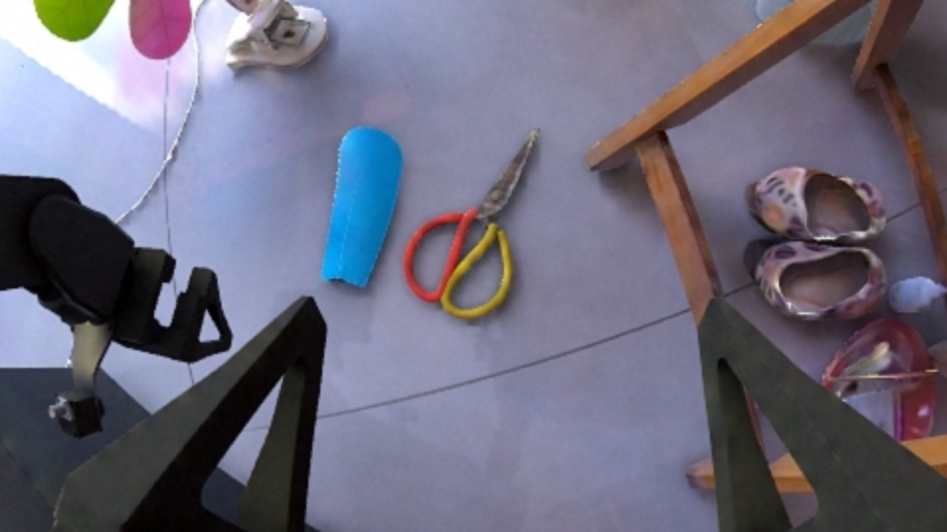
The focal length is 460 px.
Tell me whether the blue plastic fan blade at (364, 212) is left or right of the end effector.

left

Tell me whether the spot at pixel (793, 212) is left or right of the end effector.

right

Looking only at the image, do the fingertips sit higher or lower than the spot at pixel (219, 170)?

lower

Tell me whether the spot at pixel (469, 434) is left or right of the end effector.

left

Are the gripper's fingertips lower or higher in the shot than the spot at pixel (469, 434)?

higher

